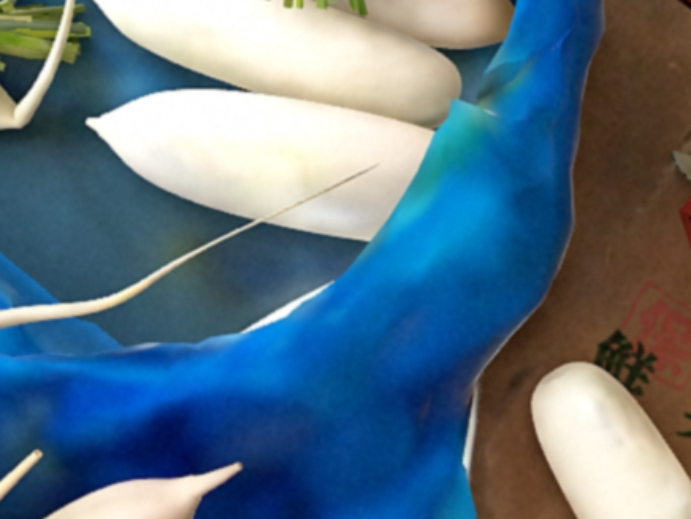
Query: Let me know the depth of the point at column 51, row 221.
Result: 49 cm
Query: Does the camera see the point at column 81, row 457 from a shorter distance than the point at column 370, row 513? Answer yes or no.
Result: yes
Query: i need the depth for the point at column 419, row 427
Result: 45 cm
